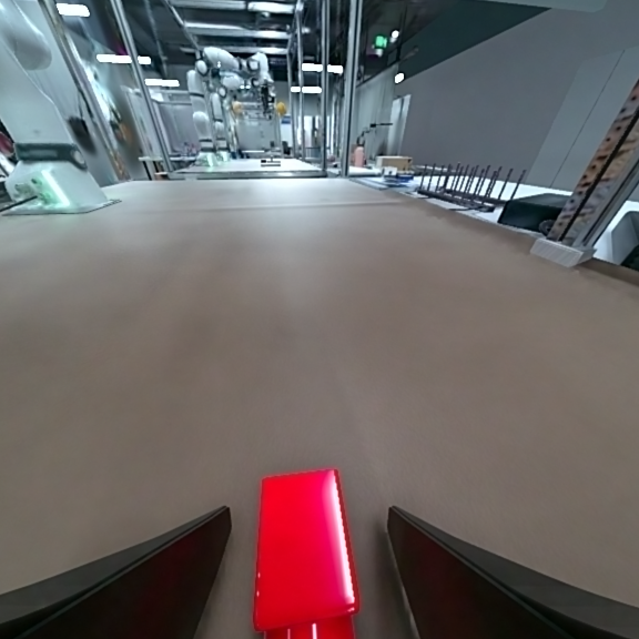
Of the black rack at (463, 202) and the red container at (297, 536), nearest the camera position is the red container.
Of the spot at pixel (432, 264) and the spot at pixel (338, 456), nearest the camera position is the spot at pixel (338, 456).
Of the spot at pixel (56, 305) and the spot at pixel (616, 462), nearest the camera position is the spot at pixel (616, 462).
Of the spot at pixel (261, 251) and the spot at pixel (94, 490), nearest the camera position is the spot at pixel (94, 490).
